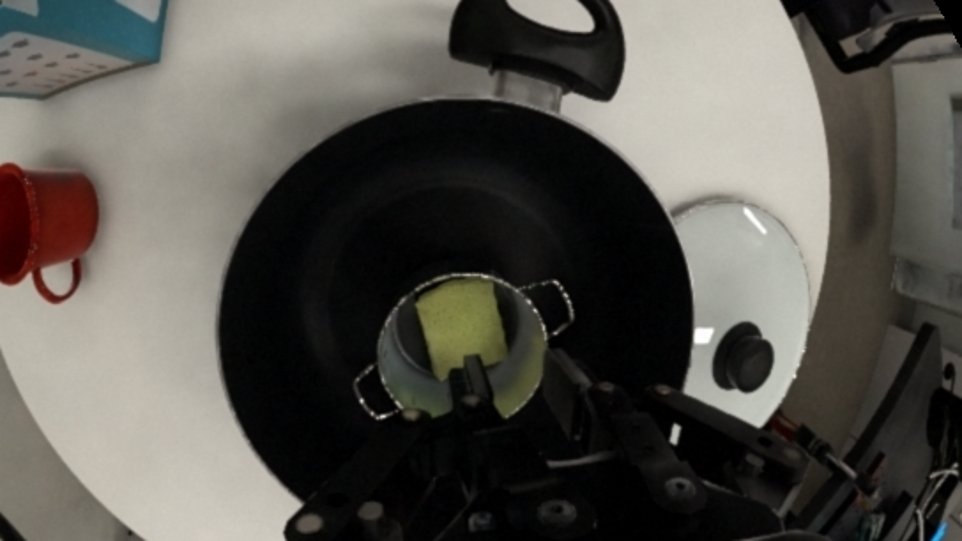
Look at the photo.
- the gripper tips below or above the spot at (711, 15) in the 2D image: below
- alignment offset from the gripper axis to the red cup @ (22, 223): 0.379 meters to the left; 0.081 meters up
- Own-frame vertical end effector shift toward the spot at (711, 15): up
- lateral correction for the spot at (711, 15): right
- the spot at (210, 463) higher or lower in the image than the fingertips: lower
